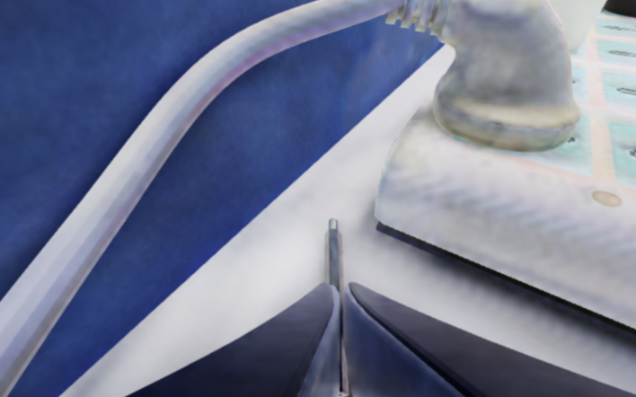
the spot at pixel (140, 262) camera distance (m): 0.074
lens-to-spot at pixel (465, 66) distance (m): 0.077
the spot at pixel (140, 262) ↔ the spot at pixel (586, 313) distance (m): 0.112
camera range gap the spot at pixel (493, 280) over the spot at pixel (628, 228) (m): 0.025
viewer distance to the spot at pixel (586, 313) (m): 0.077
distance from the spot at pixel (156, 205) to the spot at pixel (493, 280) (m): 0.093
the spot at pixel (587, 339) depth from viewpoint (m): 0.076
